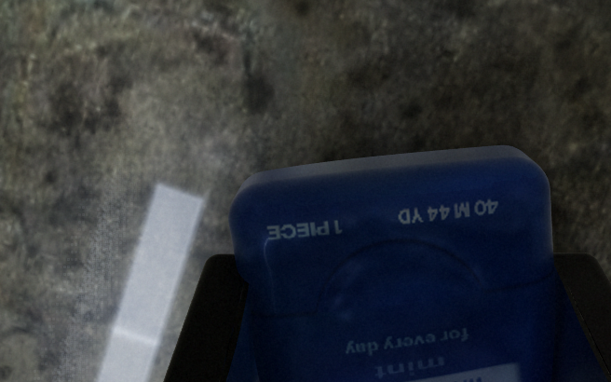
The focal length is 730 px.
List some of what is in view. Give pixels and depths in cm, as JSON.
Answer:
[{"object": "small blue floss box", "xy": [409, 342], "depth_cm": 8.9}]

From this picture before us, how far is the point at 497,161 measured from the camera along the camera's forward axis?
0.089 metres

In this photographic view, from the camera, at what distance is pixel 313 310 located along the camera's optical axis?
0.290ft

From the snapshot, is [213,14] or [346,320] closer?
[346,320]

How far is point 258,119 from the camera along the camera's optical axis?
13.3cm

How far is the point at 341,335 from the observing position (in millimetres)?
89

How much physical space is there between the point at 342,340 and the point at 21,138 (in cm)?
7.9

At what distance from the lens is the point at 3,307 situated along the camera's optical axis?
0.144 meters

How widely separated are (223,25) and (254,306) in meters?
0.060

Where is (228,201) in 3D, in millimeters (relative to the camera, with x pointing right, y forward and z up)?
(-14, 137, -2)

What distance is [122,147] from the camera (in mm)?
136

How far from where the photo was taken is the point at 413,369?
0.089m

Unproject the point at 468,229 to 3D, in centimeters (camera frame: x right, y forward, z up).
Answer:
(2.0, 8.6, -0.5)

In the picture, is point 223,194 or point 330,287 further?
point 223,194

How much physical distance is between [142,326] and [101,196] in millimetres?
27

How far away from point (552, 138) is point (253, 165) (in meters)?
0.055

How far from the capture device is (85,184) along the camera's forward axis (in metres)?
0.138
